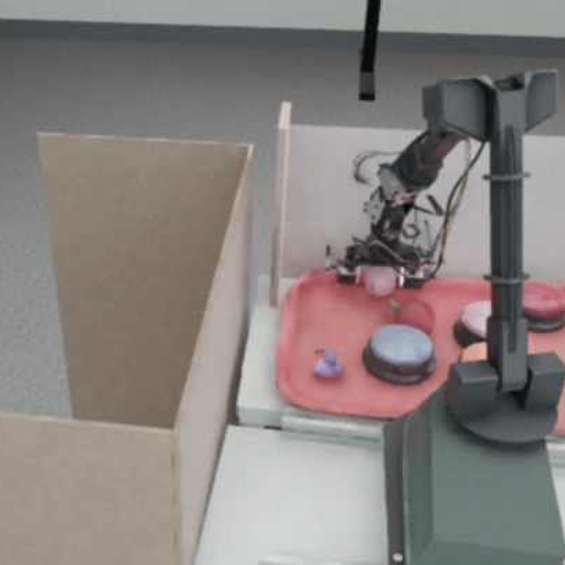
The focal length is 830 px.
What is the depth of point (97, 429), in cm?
65.9
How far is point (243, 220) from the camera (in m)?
1.04
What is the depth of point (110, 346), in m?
1.33
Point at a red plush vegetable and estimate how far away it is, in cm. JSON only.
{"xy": [418, 308], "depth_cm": 104.4}
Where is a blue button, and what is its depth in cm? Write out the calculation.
Pixel: (411, 350)
Edges: (362, 355), (434, 355)
Span in the image = 434 − 362 = 72 px
Physical span ≈ 8.5 cm
Depth = focal length × physical span / span in the image = 830 × 8.5 / 72 = 98.0 cm
